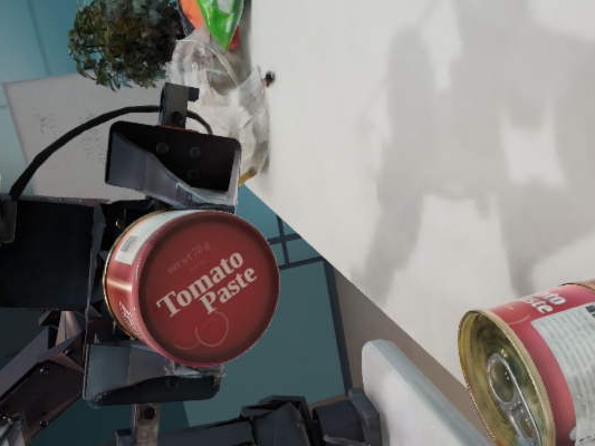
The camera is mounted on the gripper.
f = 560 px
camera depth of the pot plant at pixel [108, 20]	101.7 cm
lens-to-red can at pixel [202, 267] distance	18.7 cm
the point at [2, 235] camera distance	24.4 cm
